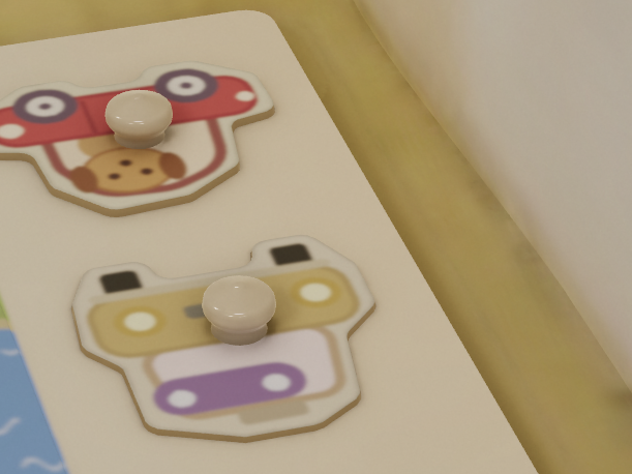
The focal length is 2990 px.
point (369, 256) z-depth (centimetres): 54.0
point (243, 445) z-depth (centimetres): 49.5
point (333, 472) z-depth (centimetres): 49.0
